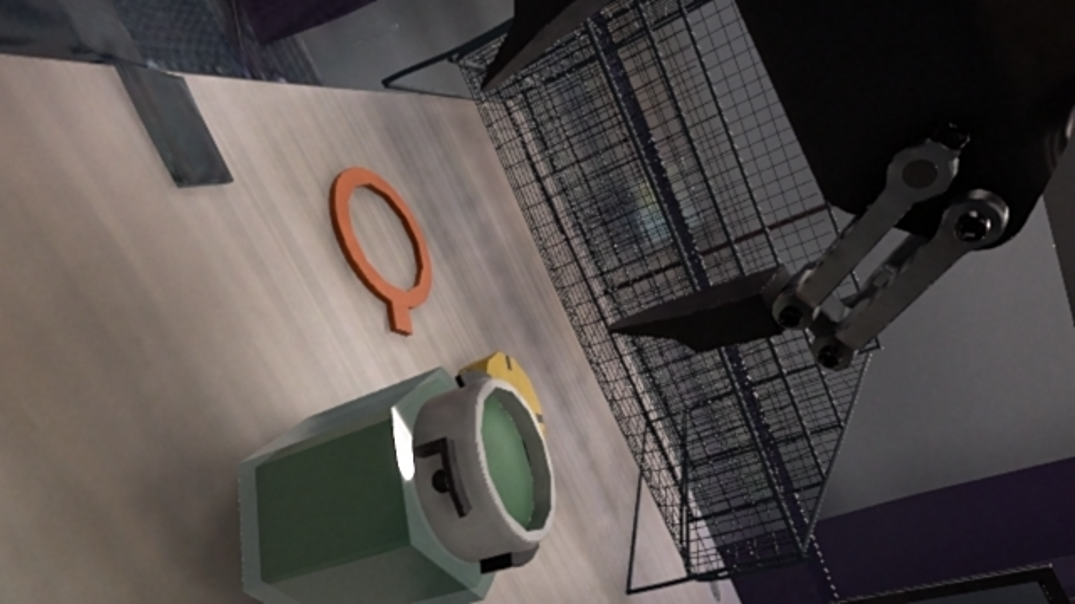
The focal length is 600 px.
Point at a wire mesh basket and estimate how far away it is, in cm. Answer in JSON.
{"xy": [469, 49], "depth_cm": 32.3}
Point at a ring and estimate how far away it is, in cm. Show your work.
Pixel: (373, 281)
Endpoints: (339, 173), (421, 305)
Apparent size = sqrt((421 - 339)**2 + (305 - 173)**2) = 155 px
Actual size ~ 6.8 cm
Distance from the camera = focal length * actual size / apparent size = 600 * 6.8 / 155 = 26.3 cm
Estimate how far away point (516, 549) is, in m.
0.150
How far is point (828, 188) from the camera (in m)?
0.131
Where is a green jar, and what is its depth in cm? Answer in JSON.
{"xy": [338, 512], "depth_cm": 14.7}
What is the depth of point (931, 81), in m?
0.112
